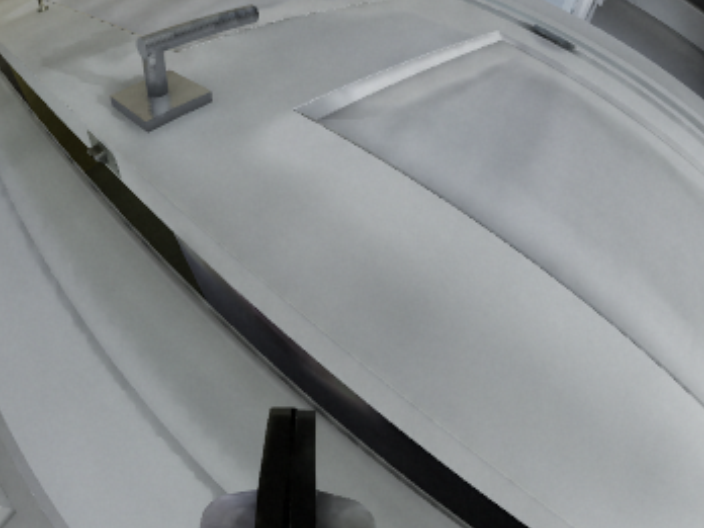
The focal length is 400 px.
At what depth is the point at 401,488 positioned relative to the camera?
242 millimetres

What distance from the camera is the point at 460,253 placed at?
24.2 centimetres

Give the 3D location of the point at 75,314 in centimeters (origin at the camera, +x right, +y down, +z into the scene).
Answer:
(-24.2, 4.5, 29.5)

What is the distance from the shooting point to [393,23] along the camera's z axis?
0.500 meters

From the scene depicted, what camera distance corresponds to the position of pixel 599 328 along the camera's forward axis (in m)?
0.226

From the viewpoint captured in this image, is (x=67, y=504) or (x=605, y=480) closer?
(x=605, y=480)

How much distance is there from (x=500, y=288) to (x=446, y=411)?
8.7cm

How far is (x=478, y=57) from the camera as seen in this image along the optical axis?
0.486 metres

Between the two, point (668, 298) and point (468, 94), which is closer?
point (668, 298)

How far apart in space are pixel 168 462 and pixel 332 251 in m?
0.192

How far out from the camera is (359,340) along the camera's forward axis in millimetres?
194

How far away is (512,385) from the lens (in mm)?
192

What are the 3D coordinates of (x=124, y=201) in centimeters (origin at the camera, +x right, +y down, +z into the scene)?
(-69.5, -19.6, 109.3)

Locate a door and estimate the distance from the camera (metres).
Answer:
[526,320], 0.219 metres

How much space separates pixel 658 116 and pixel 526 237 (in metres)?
0.561

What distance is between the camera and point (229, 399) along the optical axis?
26.4cm

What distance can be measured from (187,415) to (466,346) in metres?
0.193

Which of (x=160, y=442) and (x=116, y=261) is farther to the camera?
(x=116, y=261)
